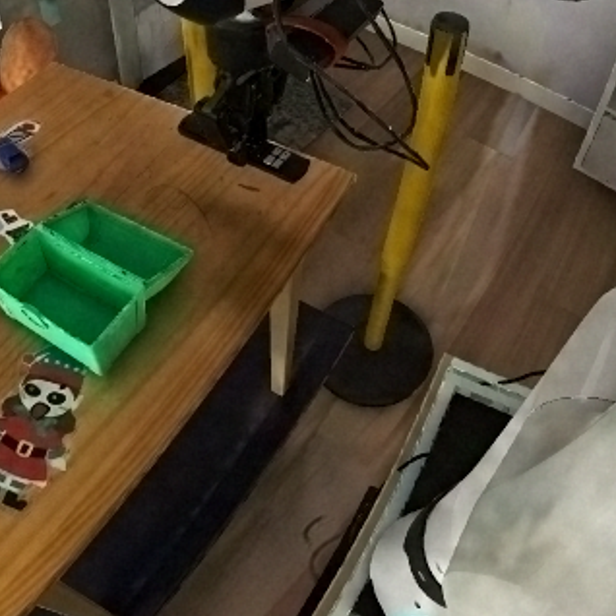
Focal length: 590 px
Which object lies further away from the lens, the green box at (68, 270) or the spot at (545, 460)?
green box at (68, 270)

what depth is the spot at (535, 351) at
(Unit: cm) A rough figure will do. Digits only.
171

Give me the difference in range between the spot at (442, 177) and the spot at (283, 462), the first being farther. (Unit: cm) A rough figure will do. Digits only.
63

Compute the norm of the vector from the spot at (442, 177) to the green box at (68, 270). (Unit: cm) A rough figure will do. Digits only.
177

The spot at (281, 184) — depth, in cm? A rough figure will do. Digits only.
66

